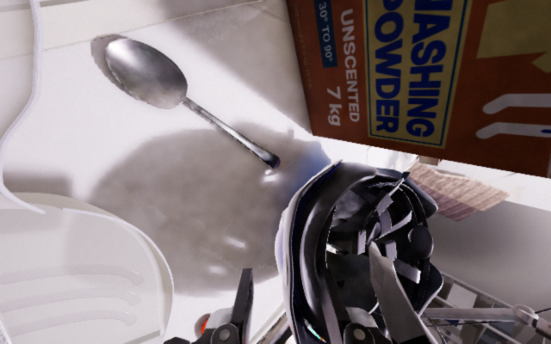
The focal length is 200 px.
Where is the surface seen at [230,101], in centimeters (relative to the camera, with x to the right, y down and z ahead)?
(-4.5, -7.1, 20.2)

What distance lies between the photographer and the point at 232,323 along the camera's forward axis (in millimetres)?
94

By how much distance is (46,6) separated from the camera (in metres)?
0.101

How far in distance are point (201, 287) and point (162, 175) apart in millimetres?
144

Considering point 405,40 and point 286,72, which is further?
point 286,72

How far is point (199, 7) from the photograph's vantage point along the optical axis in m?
0.161

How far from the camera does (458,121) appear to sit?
0.510 feet

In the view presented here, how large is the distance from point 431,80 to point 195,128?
0.651ft

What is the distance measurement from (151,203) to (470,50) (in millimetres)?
264

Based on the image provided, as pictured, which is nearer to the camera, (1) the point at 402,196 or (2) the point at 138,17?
(2) the point at 138,17

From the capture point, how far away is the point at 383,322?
0.799 feet

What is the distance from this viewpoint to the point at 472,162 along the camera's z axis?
163 mm

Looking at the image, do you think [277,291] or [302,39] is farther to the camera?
[277,291]

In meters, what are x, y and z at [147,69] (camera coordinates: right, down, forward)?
(-0.096, -0.078, 0.152)

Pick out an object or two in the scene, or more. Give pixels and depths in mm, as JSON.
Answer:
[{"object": "metal spoon", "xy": [136, 65], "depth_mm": 147}]

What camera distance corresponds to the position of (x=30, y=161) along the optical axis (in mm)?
128

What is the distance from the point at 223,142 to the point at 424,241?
290mm

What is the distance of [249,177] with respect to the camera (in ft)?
0.785
